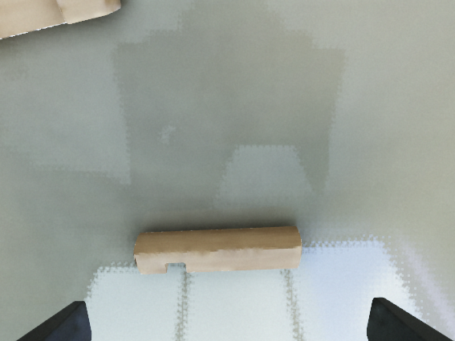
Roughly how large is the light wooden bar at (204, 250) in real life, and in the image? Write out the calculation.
Actual span ≈ 5.7 cm
Edges: (133, 253), (301, 246)
Apparent span = √((301 − 133)² + (253 − 246)²) = 168 px
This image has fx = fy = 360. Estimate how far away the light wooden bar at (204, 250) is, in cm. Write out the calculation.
Distance = focal length × actual span / apparent span = 360 × 5.7 / 168 = 12.2 cm
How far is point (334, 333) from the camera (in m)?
0.165
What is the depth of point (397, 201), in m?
0.125
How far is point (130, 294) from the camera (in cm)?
15.0
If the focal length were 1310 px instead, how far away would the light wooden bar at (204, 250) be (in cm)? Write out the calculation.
Distance = focal length × actual span / apparent span = 1310 × 5.7 / 168 = 44.4 cm
